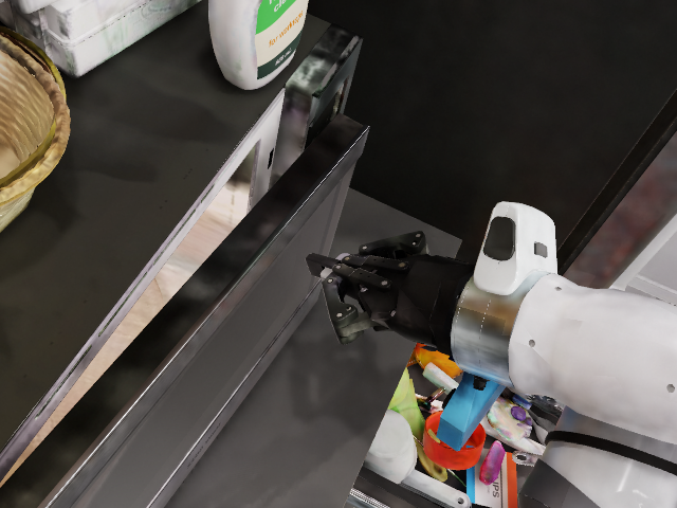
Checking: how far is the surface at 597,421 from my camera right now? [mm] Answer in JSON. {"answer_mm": 524}
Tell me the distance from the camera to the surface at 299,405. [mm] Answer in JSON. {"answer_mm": 803}
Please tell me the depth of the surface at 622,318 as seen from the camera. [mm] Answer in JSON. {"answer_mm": 466}
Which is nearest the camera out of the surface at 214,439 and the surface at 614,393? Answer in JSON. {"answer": "surface at 614,393"}
